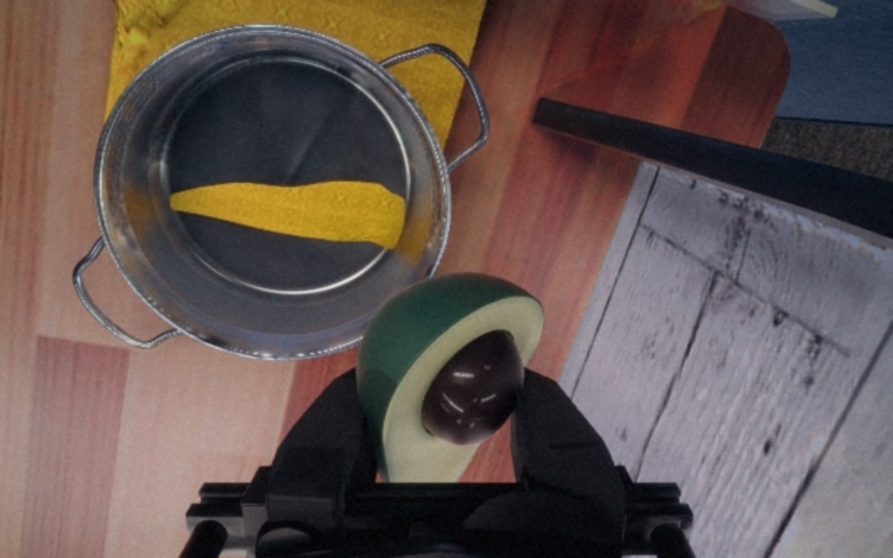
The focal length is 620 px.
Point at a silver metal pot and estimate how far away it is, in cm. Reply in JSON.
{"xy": [228, 95], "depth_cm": 19.1}
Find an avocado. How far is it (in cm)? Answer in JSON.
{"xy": [408, 362], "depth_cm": 13.2}
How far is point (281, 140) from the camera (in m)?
0.199
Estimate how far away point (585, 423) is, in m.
0.138
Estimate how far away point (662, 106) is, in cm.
22.6
